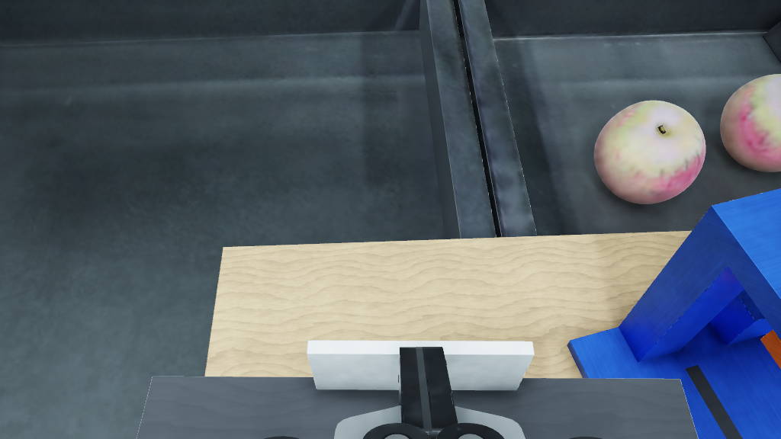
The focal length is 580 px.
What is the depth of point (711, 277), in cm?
24.4
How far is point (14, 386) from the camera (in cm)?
40.9
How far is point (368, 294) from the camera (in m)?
0.35
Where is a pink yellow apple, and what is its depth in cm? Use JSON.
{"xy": [627, 148], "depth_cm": 45.3}
